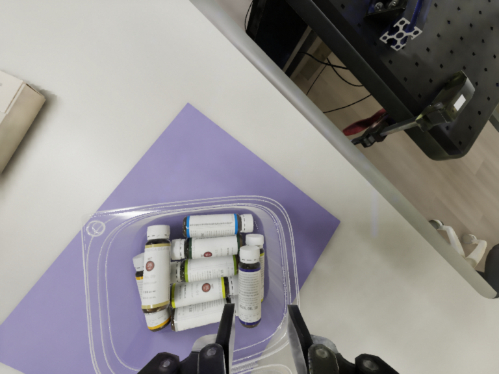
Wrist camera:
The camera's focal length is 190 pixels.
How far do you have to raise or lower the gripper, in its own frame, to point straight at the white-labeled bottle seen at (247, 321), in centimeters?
down 4.3
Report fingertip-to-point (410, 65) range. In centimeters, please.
34.0
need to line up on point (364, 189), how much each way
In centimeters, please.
right 16.5; up 9.1
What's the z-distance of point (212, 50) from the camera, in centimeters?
24.7
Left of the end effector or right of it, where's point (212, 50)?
left
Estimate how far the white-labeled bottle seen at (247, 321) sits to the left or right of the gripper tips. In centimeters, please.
left 1.0
